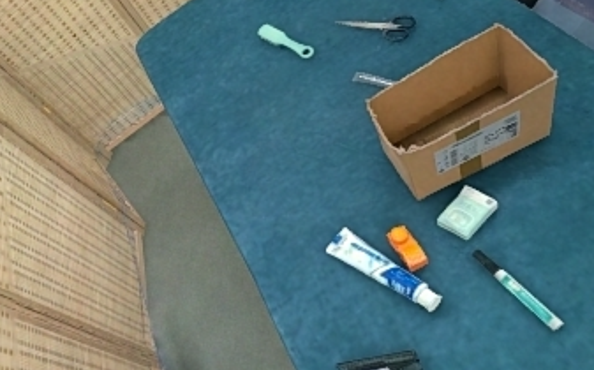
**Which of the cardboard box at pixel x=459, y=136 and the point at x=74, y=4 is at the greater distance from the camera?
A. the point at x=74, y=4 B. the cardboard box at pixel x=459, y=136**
A. the point at x=74, y=4

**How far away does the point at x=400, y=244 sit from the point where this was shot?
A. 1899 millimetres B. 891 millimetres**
B. 891 millimetres

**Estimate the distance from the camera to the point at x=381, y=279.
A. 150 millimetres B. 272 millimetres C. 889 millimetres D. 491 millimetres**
C. 889 millimetres

